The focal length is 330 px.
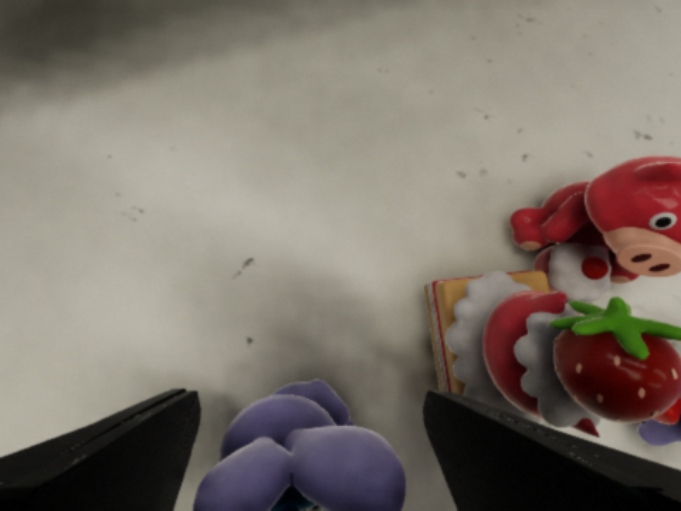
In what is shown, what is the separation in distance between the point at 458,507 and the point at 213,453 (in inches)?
3.35

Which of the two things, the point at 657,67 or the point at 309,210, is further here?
the point at 657,67

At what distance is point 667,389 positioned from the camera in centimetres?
7.1

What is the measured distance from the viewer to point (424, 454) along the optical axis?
13.1 cm

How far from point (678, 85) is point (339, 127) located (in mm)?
152

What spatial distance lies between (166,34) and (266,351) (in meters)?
0.145

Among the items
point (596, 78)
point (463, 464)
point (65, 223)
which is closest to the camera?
point (463, 464)

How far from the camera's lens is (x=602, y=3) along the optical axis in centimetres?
16.8

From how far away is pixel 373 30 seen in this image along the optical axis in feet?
0.498

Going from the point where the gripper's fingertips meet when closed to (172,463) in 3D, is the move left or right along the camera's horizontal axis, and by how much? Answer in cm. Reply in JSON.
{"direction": "left", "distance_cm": 3.4}

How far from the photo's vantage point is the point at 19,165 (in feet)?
0.403

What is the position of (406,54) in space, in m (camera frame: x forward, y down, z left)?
(0.152, -0.090, -0.028)

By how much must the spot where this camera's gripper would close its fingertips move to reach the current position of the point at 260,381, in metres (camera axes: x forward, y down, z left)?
(0.028, 0.009, 0.023)

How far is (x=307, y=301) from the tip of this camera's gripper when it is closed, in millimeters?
41

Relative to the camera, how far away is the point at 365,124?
14.5 centimetres

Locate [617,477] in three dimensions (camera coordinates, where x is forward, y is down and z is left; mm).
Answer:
(50, 30, -37)

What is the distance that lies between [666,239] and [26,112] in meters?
0.234

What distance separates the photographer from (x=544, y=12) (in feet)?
0.537

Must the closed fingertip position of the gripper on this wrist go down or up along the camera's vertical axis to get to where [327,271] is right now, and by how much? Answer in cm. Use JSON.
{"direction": "up", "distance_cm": 3.3}

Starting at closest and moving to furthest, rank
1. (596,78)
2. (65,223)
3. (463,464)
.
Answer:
(463,464)
(65,223)
(596,78)

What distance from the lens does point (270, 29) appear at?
145 millimetres

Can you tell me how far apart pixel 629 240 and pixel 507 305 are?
0.130 ft

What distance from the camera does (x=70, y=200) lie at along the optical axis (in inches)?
4.88

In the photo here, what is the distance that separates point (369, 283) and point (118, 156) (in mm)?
118

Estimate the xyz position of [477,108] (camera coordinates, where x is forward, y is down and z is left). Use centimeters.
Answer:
(15.3, -6.4, -5.8)

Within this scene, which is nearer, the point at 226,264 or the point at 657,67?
the point at 226,264
